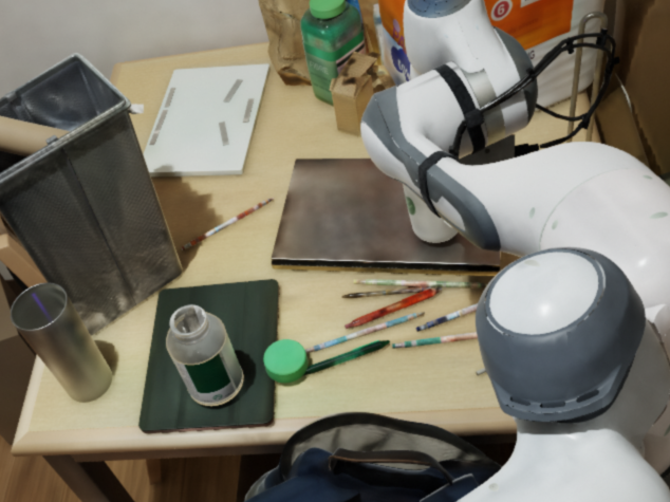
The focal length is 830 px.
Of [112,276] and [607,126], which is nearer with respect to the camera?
[112,276]

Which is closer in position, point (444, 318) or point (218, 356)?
point (218, 356)

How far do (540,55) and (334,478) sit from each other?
2.542ft

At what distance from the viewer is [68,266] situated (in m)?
1.152

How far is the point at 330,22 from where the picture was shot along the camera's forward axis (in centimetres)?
141.3

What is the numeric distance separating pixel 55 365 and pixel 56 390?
120mm

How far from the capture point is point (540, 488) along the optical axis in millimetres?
497

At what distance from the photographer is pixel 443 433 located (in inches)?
39.73

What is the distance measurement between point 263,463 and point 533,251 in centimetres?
86.3

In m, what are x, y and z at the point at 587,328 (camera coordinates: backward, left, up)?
(-0.506, -0.148, -0.046)

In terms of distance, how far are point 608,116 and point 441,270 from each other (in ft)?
1.650

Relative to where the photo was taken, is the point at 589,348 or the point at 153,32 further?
the point at 153,32

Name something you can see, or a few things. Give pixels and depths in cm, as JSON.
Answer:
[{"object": "green bottle cap", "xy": [282, 365], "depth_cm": 114.9}, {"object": "white rectangular slab", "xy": [221, 99], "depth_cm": 159.0}]

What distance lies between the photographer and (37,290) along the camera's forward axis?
1100mm

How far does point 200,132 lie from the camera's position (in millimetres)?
1536

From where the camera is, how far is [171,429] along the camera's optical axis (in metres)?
1.129

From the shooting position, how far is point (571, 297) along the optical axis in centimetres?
51.4

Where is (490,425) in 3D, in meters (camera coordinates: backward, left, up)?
(-1.095, -0.202, -0.228)
